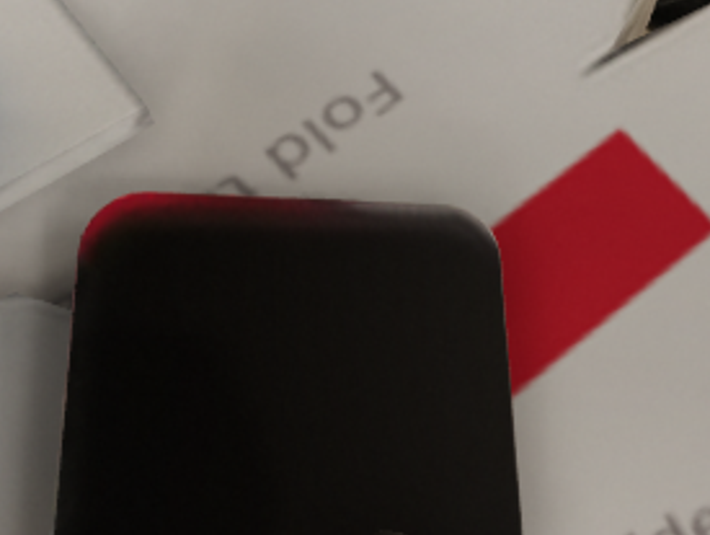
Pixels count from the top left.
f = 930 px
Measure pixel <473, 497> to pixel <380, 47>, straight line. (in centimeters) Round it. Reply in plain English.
Taking depth into account, pixel <473, 497> and pixel <380, 47> are 9cm apart.

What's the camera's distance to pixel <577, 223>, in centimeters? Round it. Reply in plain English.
From the viewpoint of this photo, pixel <577, 223> is 18cm away.

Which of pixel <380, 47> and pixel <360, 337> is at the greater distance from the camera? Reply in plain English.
Out of pixel <380, 47> and pixel <360, 337>, the one further from the camera is pixel <380, 47>.

